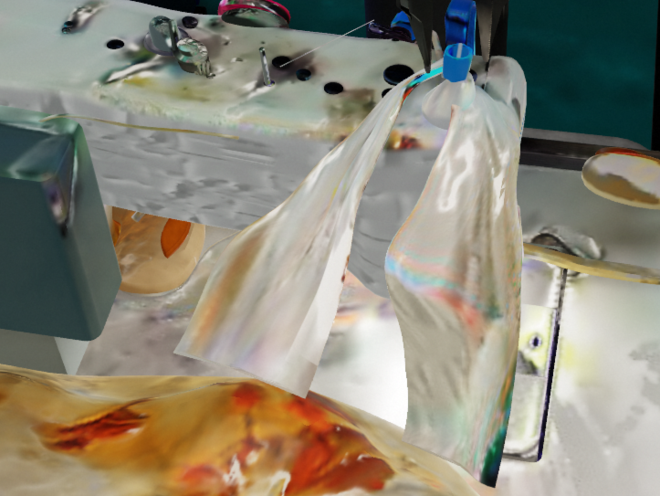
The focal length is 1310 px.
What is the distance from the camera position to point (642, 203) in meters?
0.955

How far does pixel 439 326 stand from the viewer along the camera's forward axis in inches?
25.80

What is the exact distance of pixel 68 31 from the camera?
0.775 metres

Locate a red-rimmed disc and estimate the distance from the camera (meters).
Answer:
(257, 16), 0.764 meters

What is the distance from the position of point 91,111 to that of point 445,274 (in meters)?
0.227

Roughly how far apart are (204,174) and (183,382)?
0.405 ft

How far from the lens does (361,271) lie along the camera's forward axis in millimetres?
783

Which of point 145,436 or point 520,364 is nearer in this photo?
point 145,436

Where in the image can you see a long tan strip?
[652,275]

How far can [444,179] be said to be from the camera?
678 mm

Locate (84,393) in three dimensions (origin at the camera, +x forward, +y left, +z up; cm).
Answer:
(75.0, 14.1, -8.3)

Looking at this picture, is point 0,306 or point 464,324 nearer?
point 464,324

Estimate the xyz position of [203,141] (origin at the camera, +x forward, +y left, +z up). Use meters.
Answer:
(0.725, 0.070, 0.059)

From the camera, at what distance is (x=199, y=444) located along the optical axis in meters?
0.683

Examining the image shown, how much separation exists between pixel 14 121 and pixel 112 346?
0.713ft

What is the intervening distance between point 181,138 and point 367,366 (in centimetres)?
23.5

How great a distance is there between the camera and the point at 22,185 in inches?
28.00

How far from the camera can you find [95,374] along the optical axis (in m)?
0.892

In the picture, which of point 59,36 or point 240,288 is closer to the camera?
point 240,288
